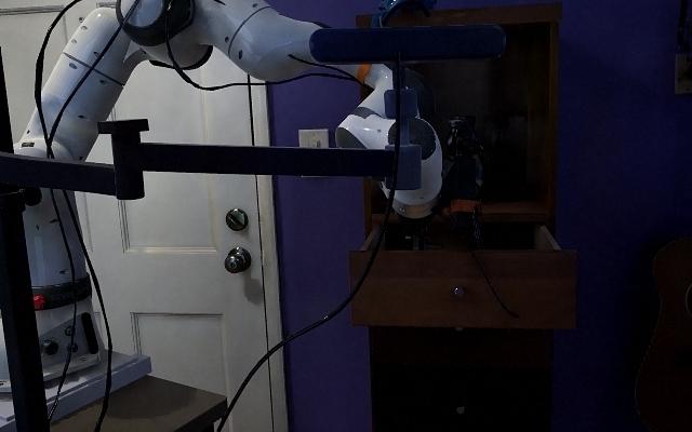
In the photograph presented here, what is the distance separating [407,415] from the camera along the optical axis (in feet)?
4.406

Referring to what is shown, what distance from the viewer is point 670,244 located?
1470mm

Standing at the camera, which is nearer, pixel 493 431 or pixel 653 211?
pixel 493 431

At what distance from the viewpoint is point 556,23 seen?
1.170m

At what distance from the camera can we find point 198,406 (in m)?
1.063

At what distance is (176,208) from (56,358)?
760 mm

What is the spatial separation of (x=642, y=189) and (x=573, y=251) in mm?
728

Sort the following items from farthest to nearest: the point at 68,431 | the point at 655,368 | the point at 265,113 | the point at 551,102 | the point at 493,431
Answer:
the point at 265,113, the point at 655,368, the point at 493,431, the point at 551,102, the point at 68,431

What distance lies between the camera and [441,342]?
4.272 feet

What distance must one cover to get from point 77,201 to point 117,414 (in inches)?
38.01

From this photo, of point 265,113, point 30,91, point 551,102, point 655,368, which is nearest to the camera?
point 551,102

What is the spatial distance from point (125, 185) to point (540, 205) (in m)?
0.940

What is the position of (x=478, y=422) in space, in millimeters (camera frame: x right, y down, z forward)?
(269, 421, 1322)

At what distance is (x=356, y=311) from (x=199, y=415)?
29.9 centimetres

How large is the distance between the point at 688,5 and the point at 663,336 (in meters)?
0.763

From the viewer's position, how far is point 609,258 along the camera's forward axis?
64.29 inches

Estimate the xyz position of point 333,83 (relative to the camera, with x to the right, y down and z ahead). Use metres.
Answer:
(-0.032, -0.338, 1.659)

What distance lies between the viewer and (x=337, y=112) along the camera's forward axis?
65.80 inches

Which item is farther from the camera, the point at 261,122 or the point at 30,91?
the point at 30,91

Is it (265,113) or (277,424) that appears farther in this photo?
(277,424)

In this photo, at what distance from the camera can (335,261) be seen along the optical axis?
1.750 m

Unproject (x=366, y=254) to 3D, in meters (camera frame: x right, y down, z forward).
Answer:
(0.032, 0.061, 1.028)

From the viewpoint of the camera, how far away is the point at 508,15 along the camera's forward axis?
1.164m
